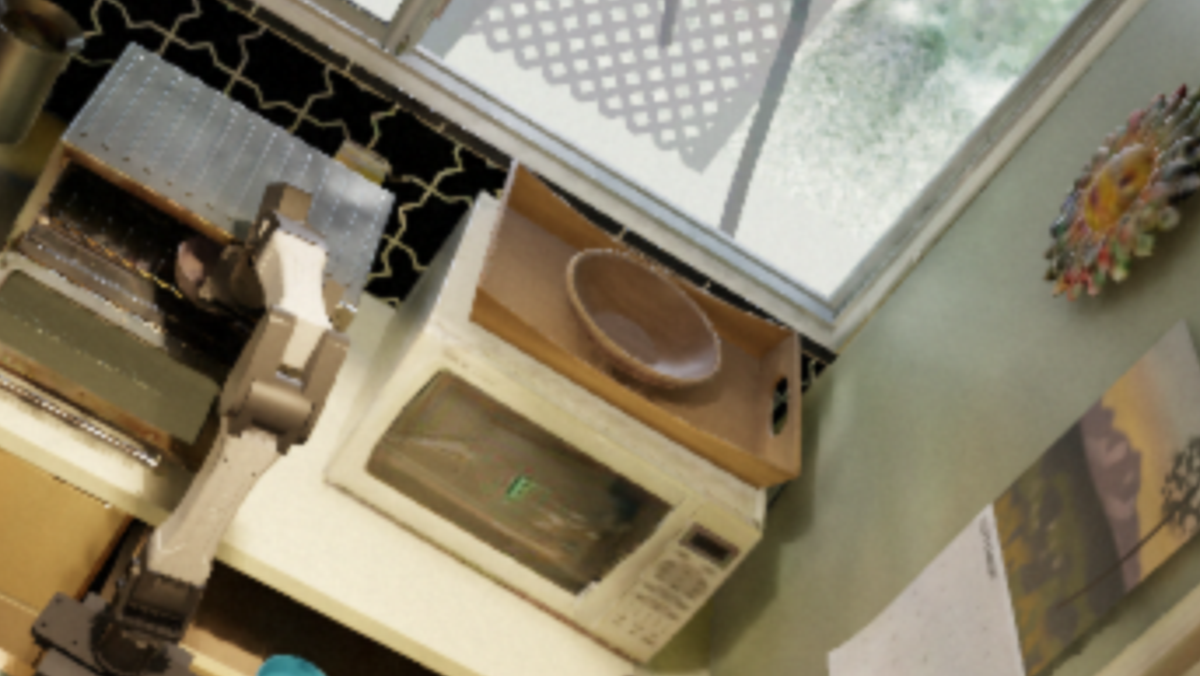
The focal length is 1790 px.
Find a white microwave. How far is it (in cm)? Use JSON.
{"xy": [428, 411], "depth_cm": 228.8}
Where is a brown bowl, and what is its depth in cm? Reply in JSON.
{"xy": [613, 316], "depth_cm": 248.0}
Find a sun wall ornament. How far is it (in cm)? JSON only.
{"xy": [1086, 236], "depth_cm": 215.2}
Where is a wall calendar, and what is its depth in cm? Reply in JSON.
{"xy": [1068, 541], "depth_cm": 188.1}
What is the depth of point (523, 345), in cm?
230.1
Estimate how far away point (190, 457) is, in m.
2.189
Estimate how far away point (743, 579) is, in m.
2.647
